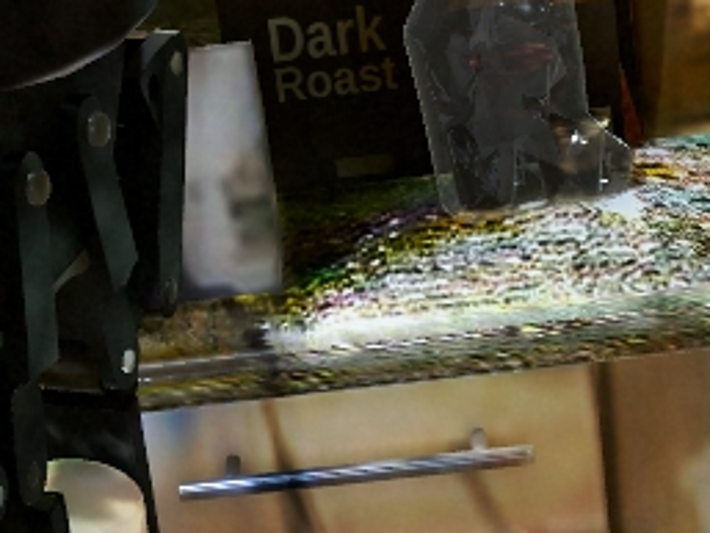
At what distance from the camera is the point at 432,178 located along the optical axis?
5.725 ft

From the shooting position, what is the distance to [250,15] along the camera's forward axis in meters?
1.704

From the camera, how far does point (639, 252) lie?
1.604 m

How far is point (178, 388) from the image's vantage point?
61.16 inches

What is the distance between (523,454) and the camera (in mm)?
1579

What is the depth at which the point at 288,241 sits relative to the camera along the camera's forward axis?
1680 mm

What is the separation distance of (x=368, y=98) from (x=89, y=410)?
1182 mm

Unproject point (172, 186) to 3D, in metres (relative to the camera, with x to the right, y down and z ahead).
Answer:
(-0.037, -0.016, 0.564)

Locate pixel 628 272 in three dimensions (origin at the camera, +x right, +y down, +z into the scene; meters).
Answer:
(0.154, 0.003, 1.582)

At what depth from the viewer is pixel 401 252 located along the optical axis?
64.74 inches

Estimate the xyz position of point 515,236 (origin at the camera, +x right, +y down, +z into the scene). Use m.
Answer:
(0.094, -0.018, 1.647)

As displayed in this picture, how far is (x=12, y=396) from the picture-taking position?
0.506 metres

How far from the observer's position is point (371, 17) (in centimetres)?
170.6

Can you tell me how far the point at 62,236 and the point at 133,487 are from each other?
6.0 centimetres
